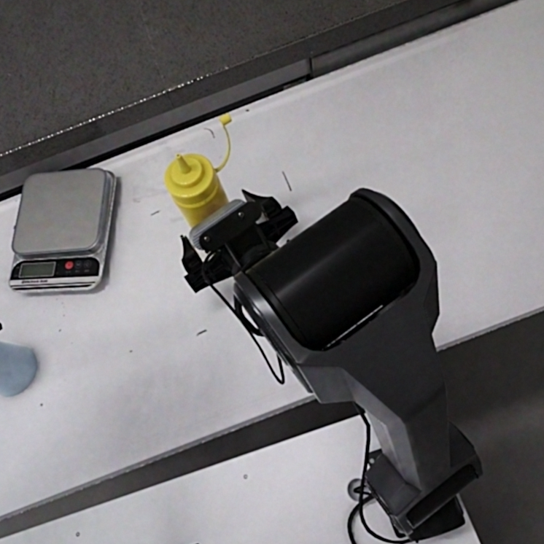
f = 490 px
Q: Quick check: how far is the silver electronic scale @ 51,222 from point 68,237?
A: 4.1 centimeters
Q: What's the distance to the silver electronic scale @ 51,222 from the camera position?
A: 73.6 centimeters
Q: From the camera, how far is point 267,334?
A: 24.5 centimeters
